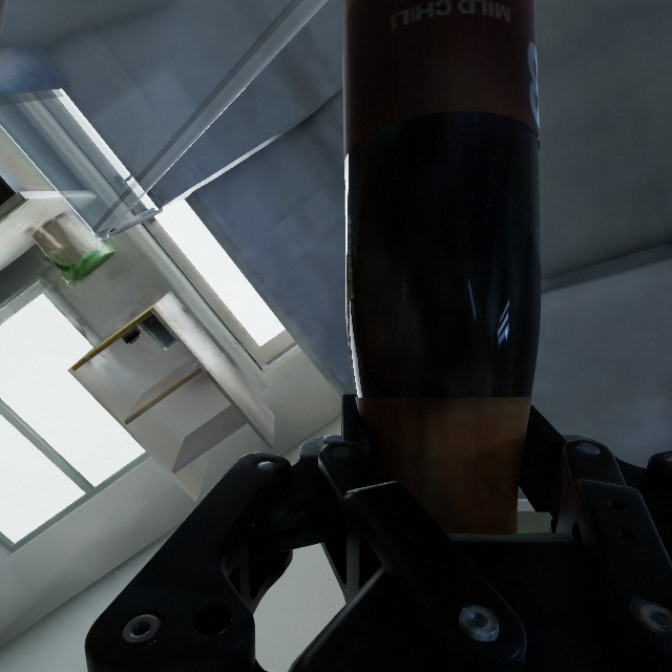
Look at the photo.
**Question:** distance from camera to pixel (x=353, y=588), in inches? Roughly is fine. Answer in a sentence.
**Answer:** The range from the camera to pixel (x=353, y=588) is 4 inches.

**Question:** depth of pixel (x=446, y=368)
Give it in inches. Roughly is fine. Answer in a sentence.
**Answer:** The estimated depth of pixel (x=446, y=368) from the camera is 5 inches.

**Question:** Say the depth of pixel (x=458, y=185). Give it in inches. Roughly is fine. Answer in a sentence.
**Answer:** The z-distance from the camera to pixel (x=458, y=185) is 5 inches.

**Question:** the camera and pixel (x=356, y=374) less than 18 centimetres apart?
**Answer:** yep

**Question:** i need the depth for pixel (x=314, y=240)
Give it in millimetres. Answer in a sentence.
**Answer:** Looking through the camera, pixel (x=314, y=240) is about 365 millimetres away.

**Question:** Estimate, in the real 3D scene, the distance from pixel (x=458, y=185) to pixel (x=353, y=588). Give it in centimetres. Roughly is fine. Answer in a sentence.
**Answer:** The 3D distance between pixel (x=458, y=185) and pixel (x=353, y=588) comes to 10 centimetres.

